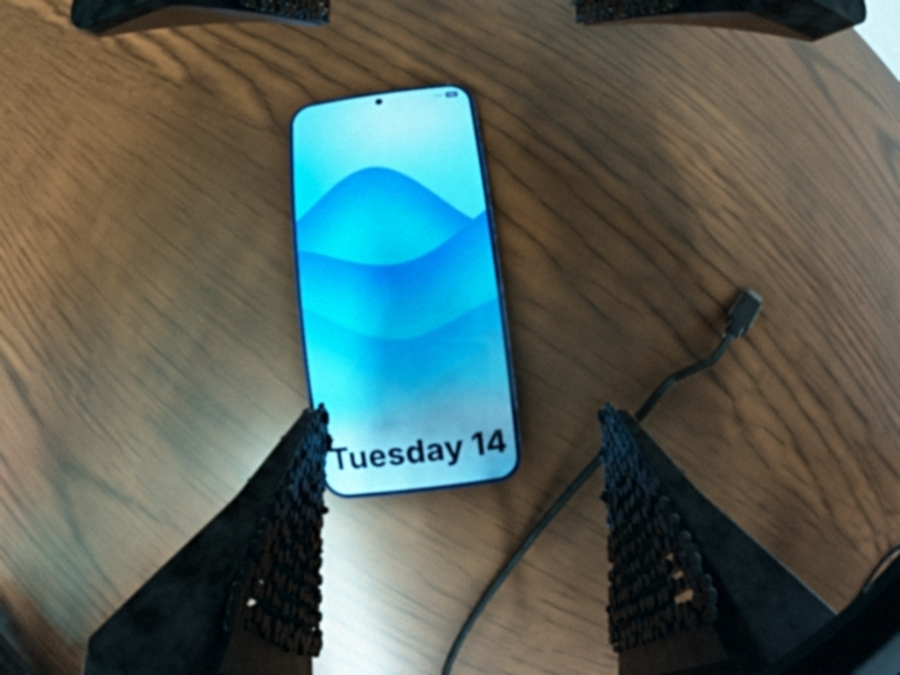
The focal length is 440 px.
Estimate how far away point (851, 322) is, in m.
0.168
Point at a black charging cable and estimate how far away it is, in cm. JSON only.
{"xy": [509, 568], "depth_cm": 15.4}
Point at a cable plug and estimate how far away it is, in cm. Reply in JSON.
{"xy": [747, 307], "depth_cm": 15.4}
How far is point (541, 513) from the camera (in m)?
0.162
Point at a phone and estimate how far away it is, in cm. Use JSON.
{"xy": [396, 320], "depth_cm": 15.5}
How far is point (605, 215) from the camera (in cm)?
16.6
